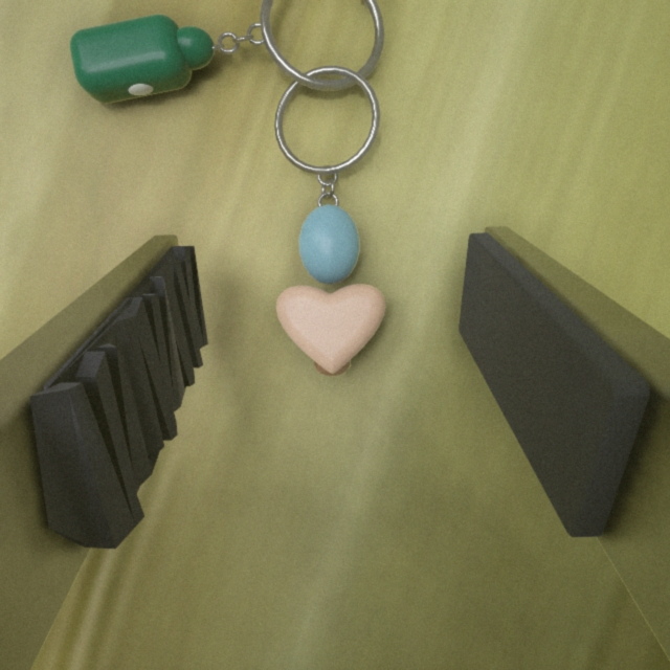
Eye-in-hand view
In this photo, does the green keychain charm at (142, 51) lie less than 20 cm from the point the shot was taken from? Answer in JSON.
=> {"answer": true}
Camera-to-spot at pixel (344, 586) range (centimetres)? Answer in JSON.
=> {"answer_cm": 10.8}
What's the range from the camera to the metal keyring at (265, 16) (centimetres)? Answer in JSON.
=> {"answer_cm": 10.1}
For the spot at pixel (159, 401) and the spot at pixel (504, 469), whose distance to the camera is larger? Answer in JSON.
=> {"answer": "spot at pixel (504, 469)"}
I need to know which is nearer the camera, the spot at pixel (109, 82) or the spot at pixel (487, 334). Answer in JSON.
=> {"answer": "spot at pixel (487, 334)"}
